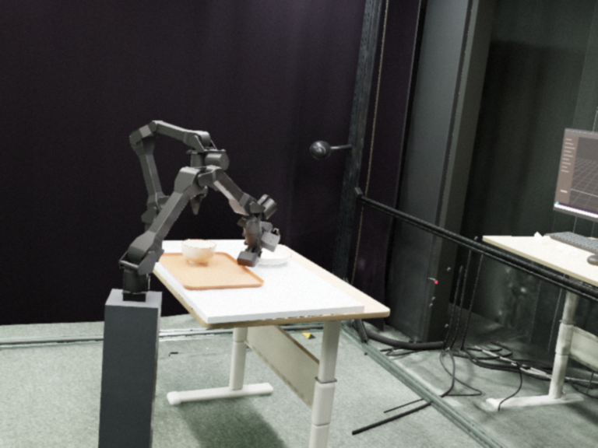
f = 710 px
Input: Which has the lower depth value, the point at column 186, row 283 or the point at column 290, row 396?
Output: point at column 186, row 283
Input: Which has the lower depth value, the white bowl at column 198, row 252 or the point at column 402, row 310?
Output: white bowl at column 198, row 252
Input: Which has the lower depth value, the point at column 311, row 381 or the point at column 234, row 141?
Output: point at column 311, row 381
